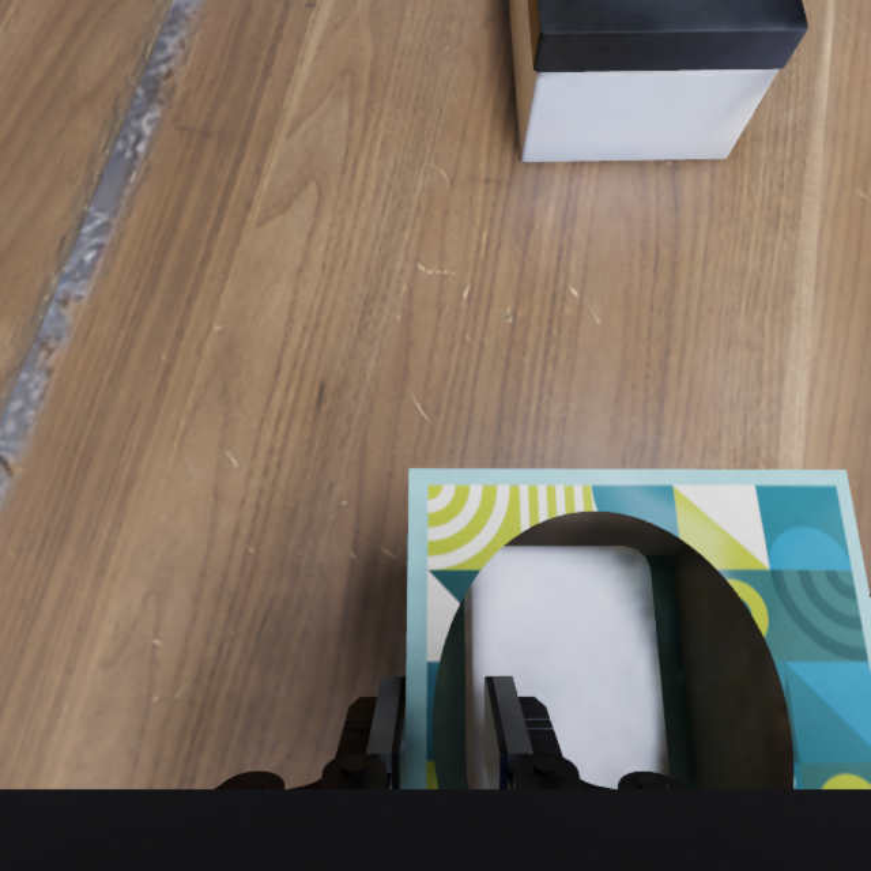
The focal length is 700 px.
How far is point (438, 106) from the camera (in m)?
0.38
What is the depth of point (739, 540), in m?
0.17
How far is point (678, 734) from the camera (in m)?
0.28
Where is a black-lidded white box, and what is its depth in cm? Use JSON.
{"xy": [566, 121], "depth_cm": 34.2}
